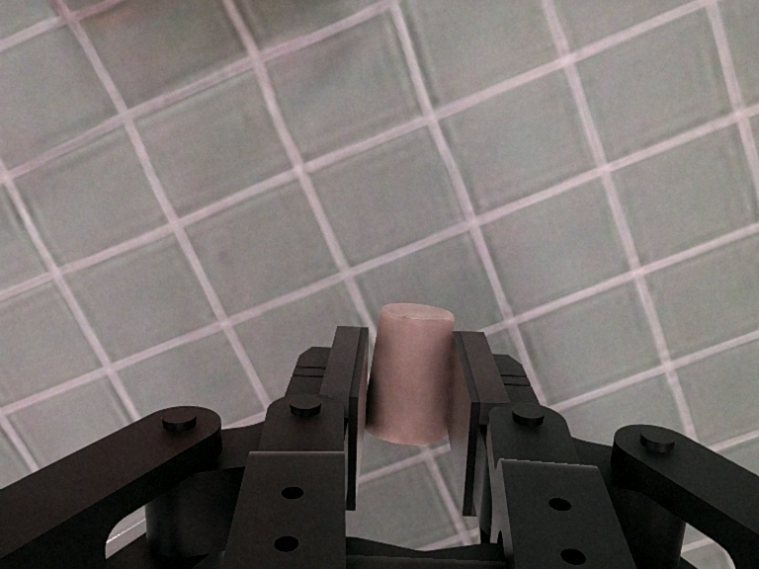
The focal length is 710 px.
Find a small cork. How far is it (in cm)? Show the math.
Location: (398, 405)
Edges: (405, 444), (413, 303)
Apparent span = √((413 - 405)² + (444 - 303)²) = 141 px
Actual span ≈ 3.0 cm
Depth = focal length × actual span / apparent span = 710 × 3.0 / 141 = 15.1 cm
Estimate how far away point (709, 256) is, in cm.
24.7
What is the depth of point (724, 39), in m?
0.23
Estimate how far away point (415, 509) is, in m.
0.28
